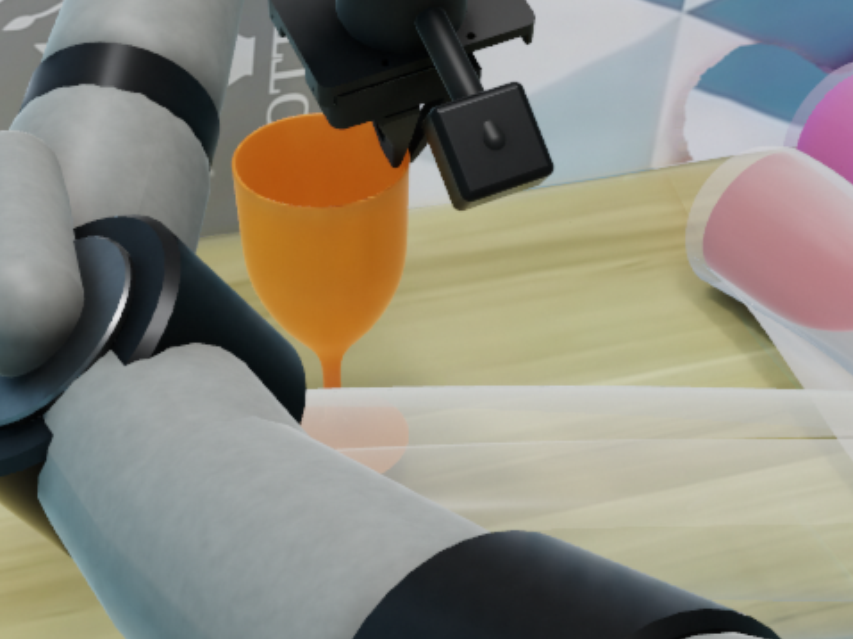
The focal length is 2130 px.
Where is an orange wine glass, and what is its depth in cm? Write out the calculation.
Position in the image: (334, 256)
Edges: (243, 250), (406, 250)
Size in pixels = 406 - 243 = 163 px
Actual size ≈ 7.7 cm
Depth = focal length · actual size / size in pixels = 2130 · 7.7 / 163 = 100.6 cm
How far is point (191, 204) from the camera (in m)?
0.663
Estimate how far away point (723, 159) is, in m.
1.369
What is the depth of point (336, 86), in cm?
89.3
